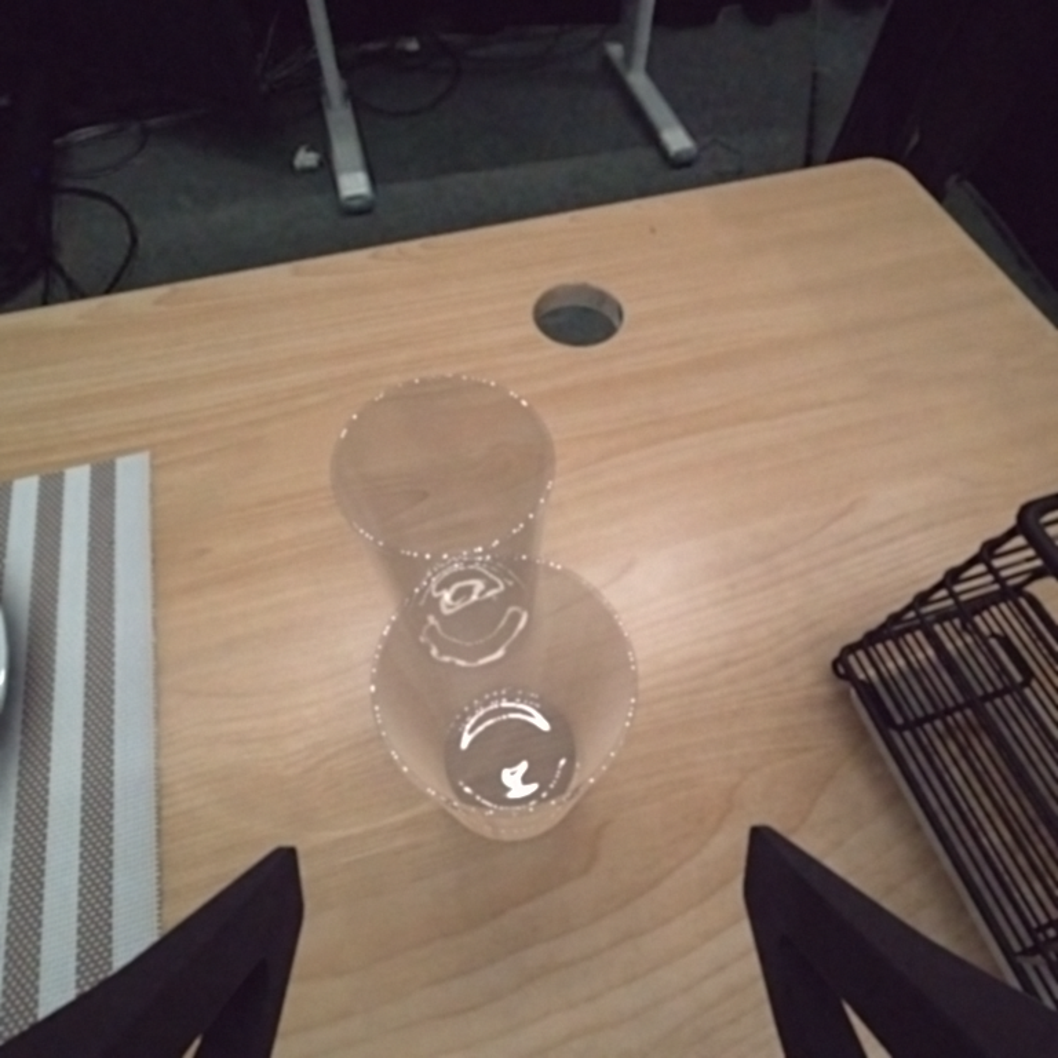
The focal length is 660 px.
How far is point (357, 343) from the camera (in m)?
0.35
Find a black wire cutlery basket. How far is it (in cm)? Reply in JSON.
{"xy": [1006, 652], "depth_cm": 23.8}
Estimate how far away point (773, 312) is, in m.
0.37
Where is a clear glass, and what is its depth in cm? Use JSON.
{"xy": [515, 743], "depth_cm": 24.4}
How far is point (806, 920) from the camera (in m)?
0.08
